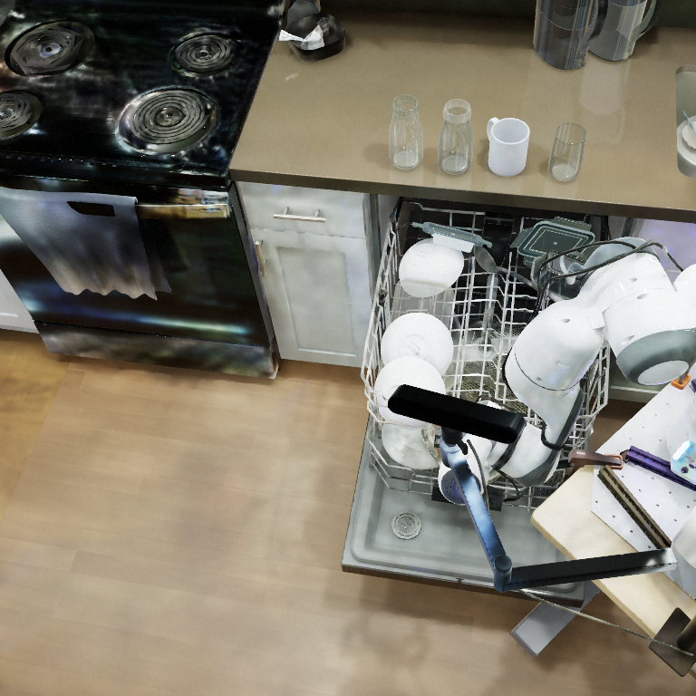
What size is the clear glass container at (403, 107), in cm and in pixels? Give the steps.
Real size: about 16.8 cm
Opposite edges: (406, 94), (406, 170)
Size in the image = 170 - 94 = 76 px
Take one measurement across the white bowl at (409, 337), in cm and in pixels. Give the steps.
Real size: about 16.1 cm
Opposite edges: (383, 335), (453, 348)
Size in the image = sqrt((453 - 383)^2 + (348 - 335)^2) = 71 px
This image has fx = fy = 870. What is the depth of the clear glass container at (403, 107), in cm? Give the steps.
Distance from the camera = focal length * real size / size in the image = 870 * 16.8 / 76 = 192.3 cm
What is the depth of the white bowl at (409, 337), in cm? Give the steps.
Distance from the camera = focal length * real size / size in the image = 870 * 16.1 / 71 = 197.3 cm
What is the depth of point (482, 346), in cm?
207.2
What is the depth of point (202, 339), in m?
2.61
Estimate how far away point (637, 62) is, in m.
2.11
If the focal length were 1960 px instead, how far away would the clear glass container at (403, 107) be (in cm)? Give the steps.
Distance from the camera = focal length * real size / size in the image = 1960 * 16.8 / 76 = 433.3 cm
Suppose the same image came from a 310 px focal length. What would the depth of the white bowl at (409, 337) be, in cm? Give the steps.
Distance from the camera = focal length * real size / size in the image = 310 * 16.1 / 71 = 70.3 cm
